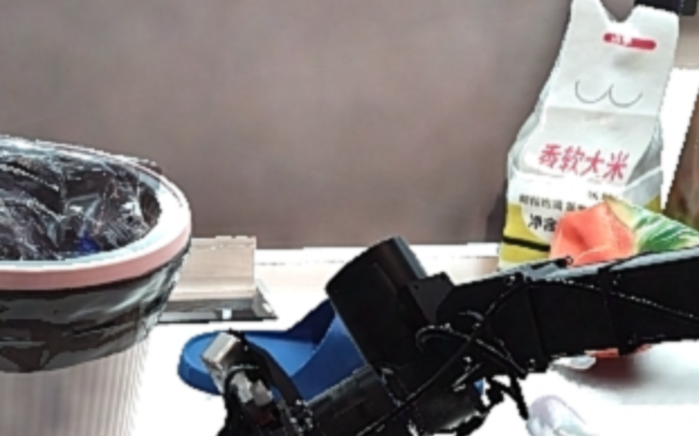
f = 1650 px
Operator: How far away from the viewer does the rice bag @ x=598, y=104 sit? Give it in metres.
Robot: 1.75 metres
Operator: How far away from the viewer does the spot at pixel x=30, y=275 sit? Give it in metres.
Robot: 1.05 metres
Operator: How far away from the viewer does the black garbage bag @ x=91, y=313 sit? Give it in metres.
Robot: 1.08 metres
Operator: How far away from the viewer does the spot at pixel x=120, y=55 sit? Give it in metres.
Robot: 1.62 metres
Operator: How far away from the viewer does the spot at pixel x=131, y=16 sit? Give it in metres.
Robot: 1.61 metres
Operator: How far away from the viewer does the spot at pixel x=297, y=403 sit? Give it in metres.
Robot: 1.00 metres
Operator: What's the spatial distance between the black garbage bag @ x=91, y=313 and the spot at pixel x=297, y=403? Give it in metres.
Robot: 0.17 metres
